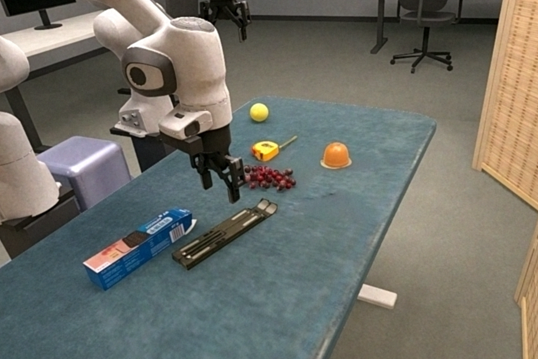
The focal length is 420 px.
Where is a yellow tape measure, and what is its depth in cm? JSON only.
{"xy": [260, 152], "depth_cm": 119.9}
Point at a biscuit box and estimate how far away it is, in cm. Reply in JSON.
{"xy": [113, 269], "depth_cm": 79.8}
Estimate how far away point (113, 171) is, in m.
1.295
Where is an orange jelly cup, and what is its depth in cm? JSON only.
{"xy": [338, 154], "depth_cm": 112.9}
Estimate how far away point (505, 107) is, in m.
2.182
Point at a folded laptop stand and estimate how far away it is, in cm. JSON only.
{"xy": [256, 214], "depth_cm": 95.5}
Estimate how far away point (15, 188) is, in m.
0.974
